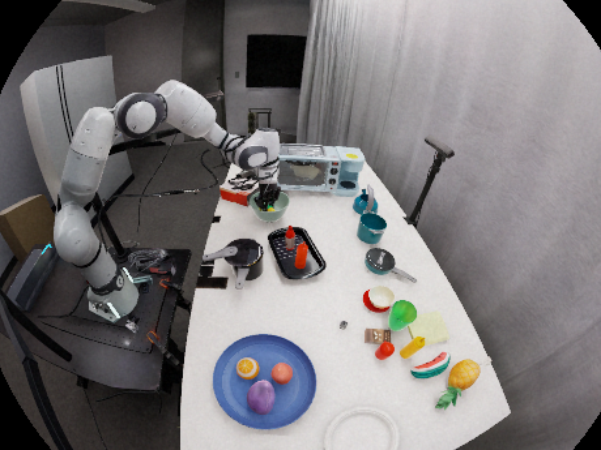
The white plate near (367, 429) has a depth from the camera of 38.6 centimeters.
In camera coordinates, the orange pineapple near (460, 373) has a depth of 42.5 centimeters.
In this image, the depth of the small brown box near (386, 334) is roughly 58.1 centimeters.
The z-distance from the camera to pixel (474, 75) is 70.4 centimeters.
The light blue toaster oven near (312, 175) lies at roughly 108.7 centimeters from the camera.
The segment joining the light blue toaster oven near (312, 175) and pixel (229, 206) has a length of 41.7 centimeters.
